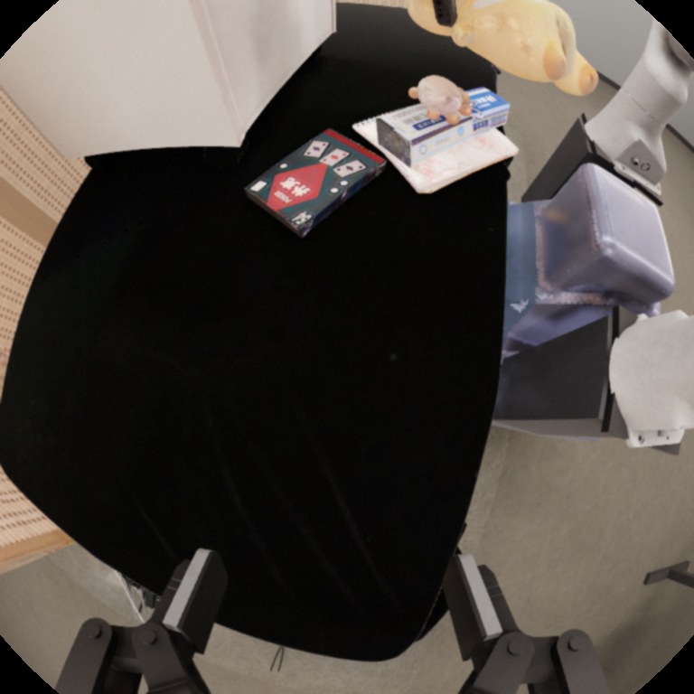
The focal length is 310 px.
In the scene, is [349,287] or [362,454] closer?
[362,454]

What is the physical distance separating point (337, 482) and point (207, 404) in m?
0.150

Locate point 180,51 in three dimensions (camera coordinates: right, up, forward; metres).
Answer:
(-0.147, 0.260, 0.155)

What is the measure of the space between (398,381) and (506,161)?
1.209ft

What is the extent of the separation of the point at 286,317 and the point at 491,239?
25.4cm

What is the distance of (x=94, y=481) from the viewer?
26.5 centimetres

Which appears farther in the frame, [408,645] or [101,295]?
[101,295]

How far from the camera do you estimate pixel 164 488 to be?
0.268 m

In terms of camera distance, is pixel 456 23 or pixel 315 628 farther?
pixel 315 628

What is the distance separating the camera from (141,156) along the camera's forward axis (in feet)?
1.207

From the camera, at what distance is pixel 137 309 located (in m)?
0.310

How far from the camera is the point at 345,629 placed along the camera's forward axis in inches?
9.29

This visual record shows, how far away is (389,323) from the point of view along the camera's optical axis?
12.03 inches

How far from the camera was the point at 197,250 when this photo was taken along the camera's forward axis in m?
0.325

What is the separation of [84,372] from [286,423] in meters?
0.277

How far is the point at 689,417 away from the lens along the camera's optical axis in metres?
0.181

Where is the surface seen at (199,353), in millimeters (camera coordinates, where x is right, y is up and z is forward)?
(-154, -7, 299)
